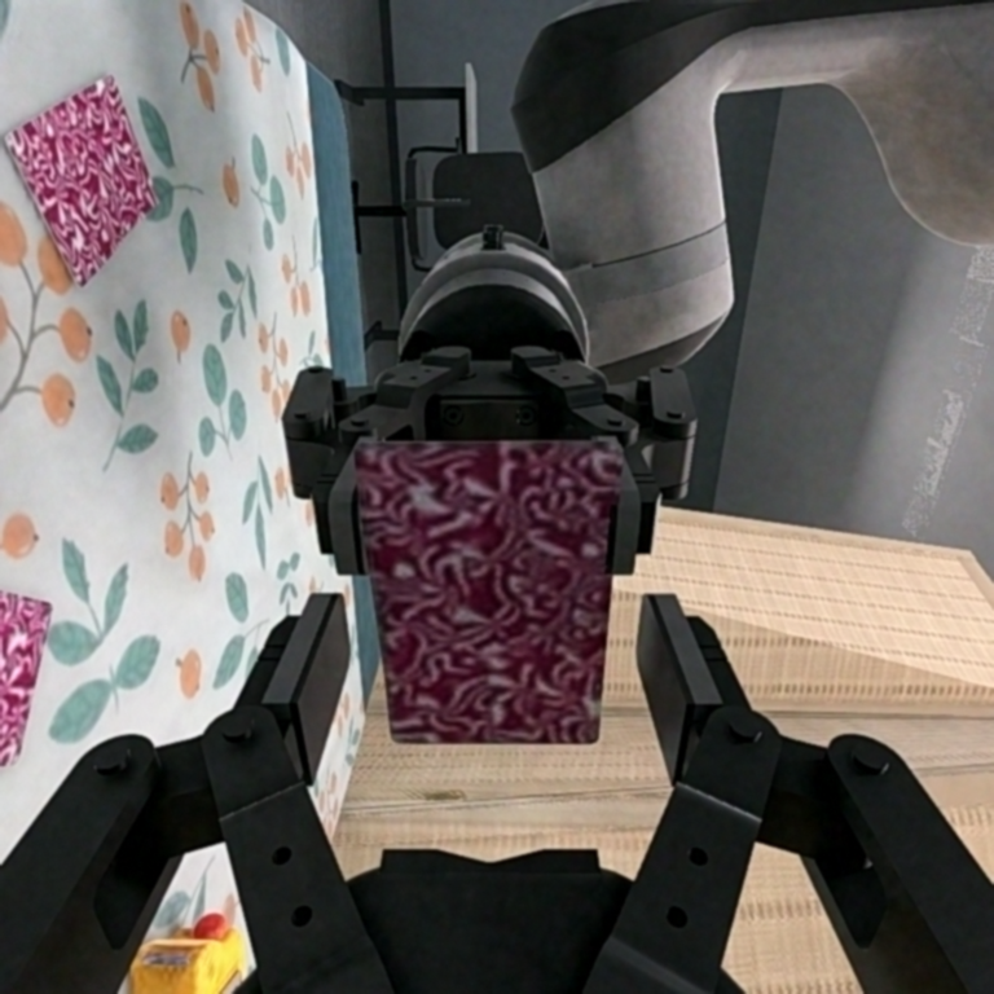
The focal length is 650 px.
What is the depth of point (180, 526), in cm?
35.3
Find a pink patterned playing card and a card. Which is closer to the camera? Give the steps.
Pink patterned playing card: pixel (87, 193), depth: about 27.0 cm
Card: pixel (471, 575), depth: about 15.1 cm
Compare the depths: 15.1 < 27.0
Answer: card
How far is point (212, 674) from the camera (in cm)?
39.3
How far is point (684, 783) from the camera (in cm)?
10.1
